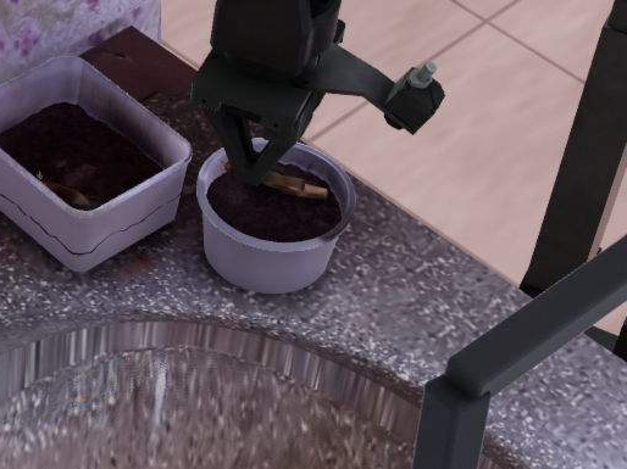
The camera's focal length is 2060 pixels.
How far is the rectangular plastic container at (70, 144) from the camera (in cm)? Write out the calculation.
True size ≈ 11.2 cm
Opposite edges: (15, 223), (127, 93)
Size in pixels = √((127 − 15)² + (223 − 93)²) = 172 px
Depth = focal length × true size ÷ size in pixels = 2060 × 11.2 ÷ 172 = 134.1 cm
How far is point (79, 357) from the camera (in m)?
1.296
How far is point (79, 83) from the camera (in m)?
1.373
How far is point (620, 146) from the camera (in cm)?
164.6
